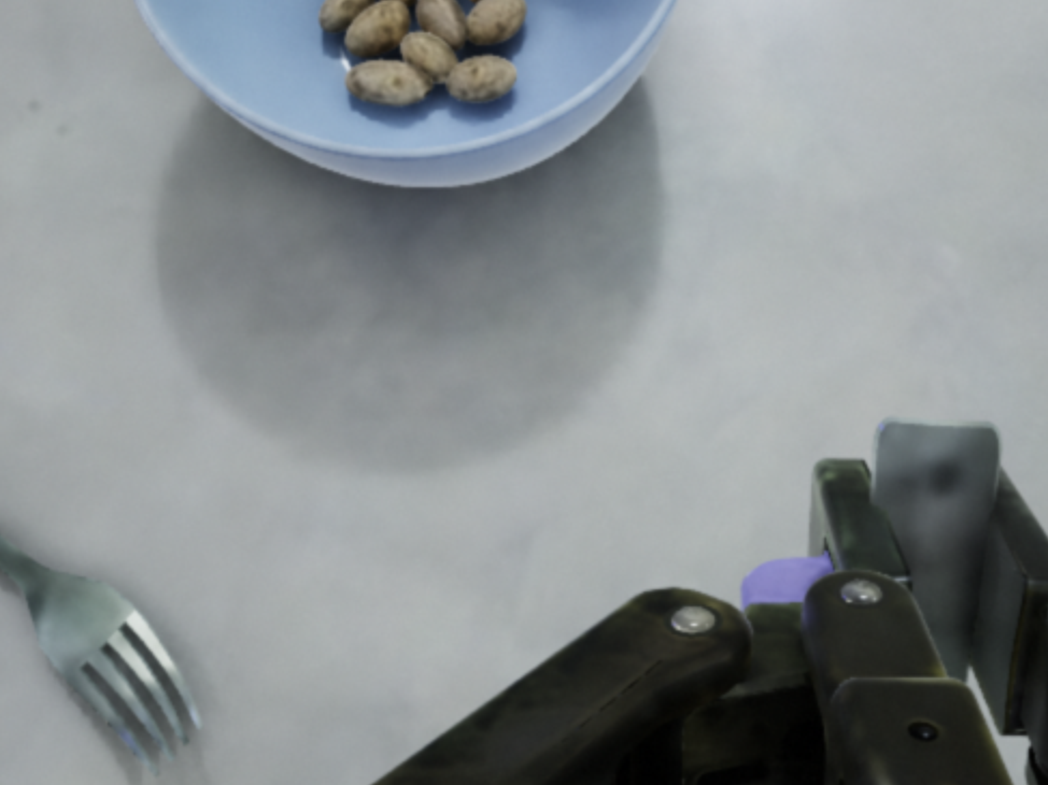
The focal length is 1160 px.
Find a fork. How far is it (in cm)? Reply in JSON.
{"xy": [72, 633], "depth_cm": 32.7}
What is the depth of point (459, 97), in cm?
35.2
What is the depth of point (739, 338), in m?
0.35
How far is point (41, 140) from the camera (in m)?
0.36
